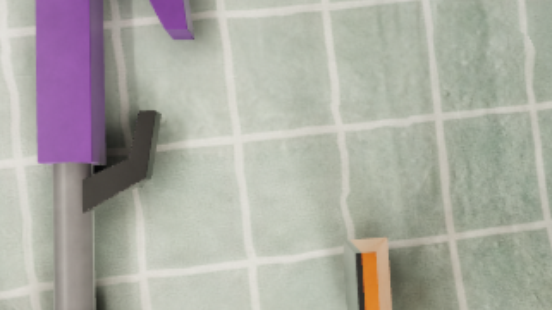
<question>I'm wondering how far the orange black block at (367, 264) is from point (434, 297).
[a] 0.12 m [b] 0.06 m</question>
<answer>[b]</answer>
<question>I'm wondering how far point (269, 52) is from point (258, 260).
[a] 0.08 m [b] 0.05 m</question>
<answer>[a]</answer>
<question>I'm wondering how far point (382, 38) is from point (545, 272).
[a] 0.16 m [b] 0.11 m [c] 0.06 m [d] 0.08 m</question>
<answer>[b]</answer>
